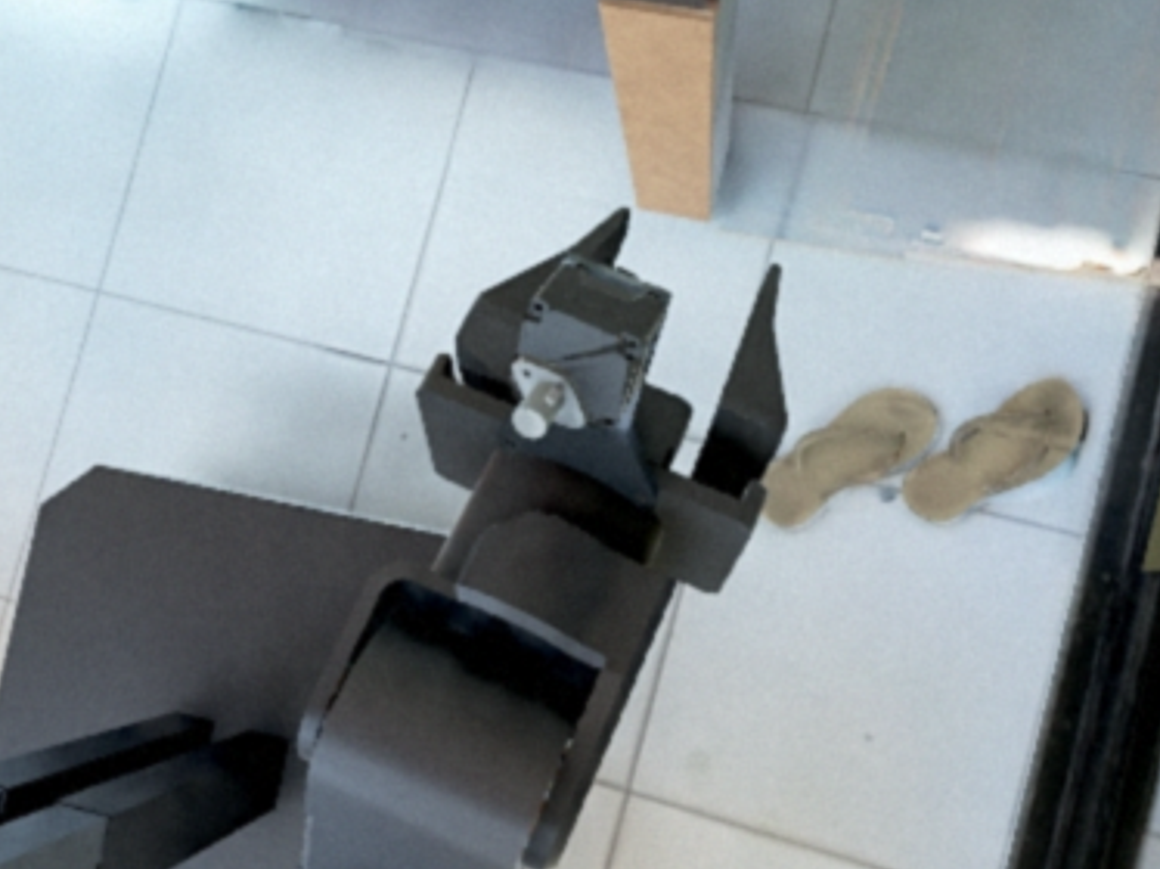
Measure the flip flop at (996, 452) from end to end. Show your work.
Physical span ≈ 25.5 cm
Edge pixels: (906, 505), (1082, 403)
Span in the image = sqrt((1082 - 906)^2 + (505 - 403)^2) = 203 px
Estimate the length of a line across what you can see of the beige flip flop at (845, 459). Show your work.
Physical span ≈ 8.4 cm
Edge pixels: (825, 428), (861, 483)
Span in the image = sqrt((861 - 825)^2 + (483 - 428)^2) = 66 px
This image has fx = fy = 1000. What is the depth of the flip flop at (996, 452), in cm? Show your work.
Distance from the camera = focal length * physical span / span in the image = 1000 * 25.5 / 203 = 125.6 cm
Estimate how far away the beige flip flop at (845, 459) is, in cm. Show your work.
Distance from the camera = focal length * physical span / span in the image = 1000 * 8.4 / 66 = 127.3 cm
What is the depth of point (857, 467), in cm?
131.3
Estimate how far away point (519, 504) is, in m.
0.272
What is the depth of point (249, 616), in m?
1.163
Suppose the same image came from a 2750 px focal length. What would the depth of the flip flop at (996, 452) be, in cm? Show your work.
Distance from the camera = focal length * physical span / span in the image = 2750 * 25.5 / 203 = 345.4 cm
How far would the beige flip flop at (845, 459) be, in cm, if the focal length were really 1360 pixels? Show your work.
Distance from the camera = focal length * physical span / span in the image = 1360 * 8.4 / 66 = 173.1 cm
